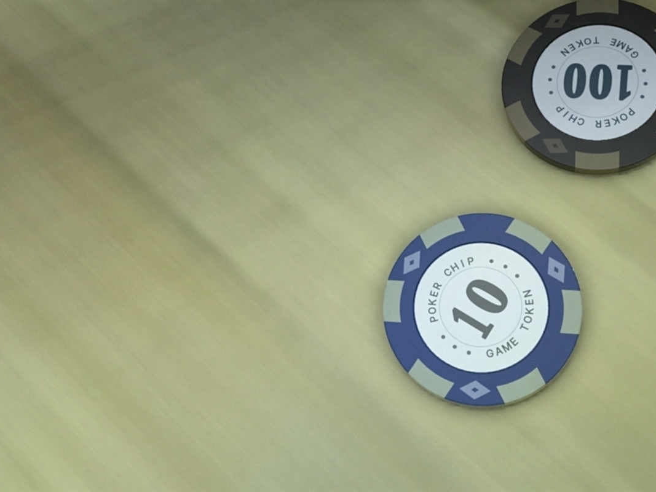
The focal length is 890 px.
**Question:** Quick one: depth of the black chip at (x=578, y=93)?
1. 18.9 cm
2. 12.5 cm
**Answer:** 1

**Question:** At what distance from the camera does the blue chip at (x=478, y=318) appear?
1. 18.0 cm
2. 8.8 cm
3. 75.4 cm
4. 36.9 cm
**Answer:** 1

**Question:** The spot at (x=373, y=51) from the black chip at (x=578, y=93), distance?
1. 8.8 cm
2. 1.4 cm
3. 2.6 cm
4. 4.8 cm
**Answer:** 4

**Question:** camera to the spot at (x=42, y=465) distance pls
1. 19.4 cm
2. 6.4 cm
3. 34.0 cm
4. 11.1 cm
**Answer:** 1

**Question:** I need to know which of the spot at (x=373, y=51) and the spot at (x=456, y=481) is farther from the camera.
1. the spot at (x=373, y=51)
2. the spot at (x=456, y=481)
**Answer:** 1

**Question:** Depth estimate for the spot at (x=115, y=165), please.
1. 21.1 cm
2. 10.0 cm
**Answer:** 1

**Question:** In this image, which is closer: the spot at (x=7, y=249) or the spot at (x=426, y=380)?
1. the spot at (x=426, y=380)
2. the spot at (x=7, y=249)
**Answer:** 1

